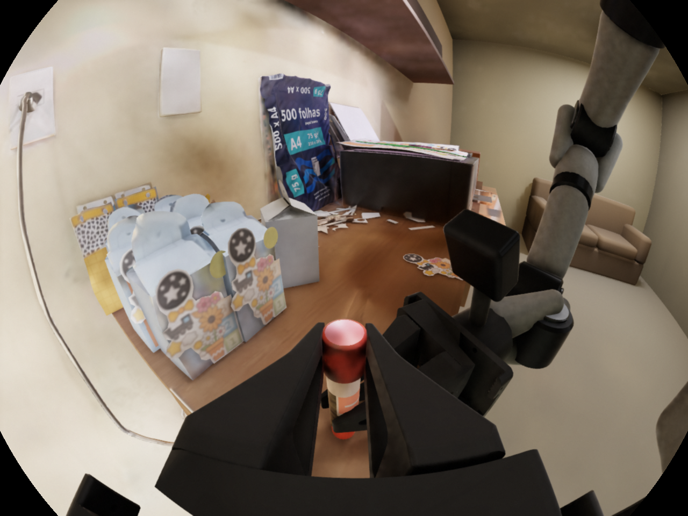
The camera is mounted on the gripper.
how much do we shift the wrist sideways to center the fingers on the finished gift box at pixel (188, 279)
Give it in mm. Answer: left 119mm
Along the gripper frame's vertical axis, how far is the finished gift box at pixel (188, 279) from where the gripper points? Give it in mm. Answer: down 12mm
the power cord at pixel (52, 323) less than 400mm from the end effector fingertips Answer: yes
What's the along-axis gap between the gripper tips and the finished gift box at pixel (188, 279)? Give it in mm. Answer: approximately 62mm
